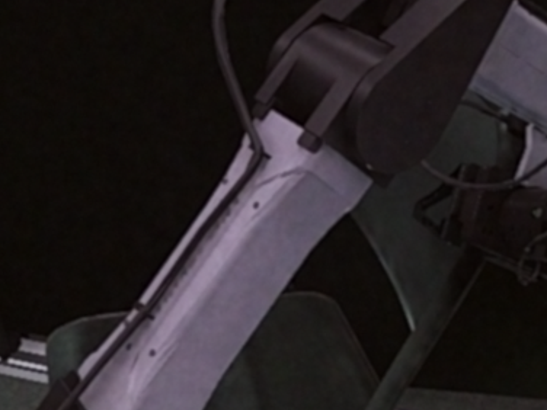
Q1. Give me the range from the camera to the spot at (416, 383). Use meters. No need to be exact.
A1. 1.6 meters

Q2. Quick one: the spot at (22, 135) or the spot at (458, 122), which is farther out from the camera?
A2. The spot at (22, 135)

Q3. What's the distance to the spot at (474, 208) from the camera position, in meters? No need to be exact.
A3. 0.8 meters

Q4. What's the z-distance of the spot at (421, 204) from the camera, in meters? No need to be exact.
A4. 0.9 meters

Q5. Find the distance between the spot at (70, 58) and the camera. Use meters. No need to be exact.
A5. 1.5 meters

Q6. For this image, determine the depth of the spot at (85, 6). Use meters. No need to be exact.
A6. 1.4 meters

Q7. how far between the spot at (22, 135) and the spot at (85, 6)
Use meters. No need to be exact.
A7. 0.3 meters

